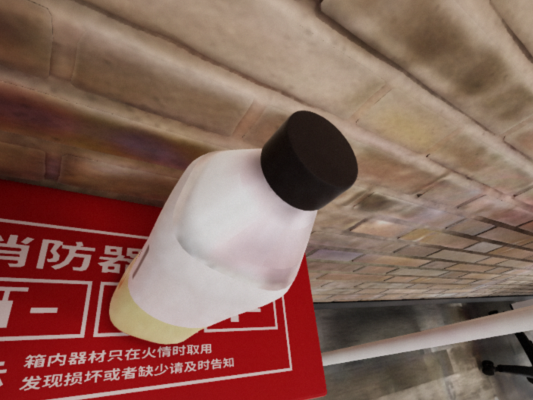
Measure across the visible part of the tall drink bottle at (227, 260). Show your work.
Real size ≈ 7.2 cm
Opposite edges: (156, 219), (284, 294)
Apparent size = √((284 − 156)² + (294 − 219)²) = 148 px
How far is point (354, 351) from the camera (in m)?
0.689
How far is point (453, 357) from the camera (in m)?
1.427
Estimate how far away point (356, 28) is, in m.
0.198
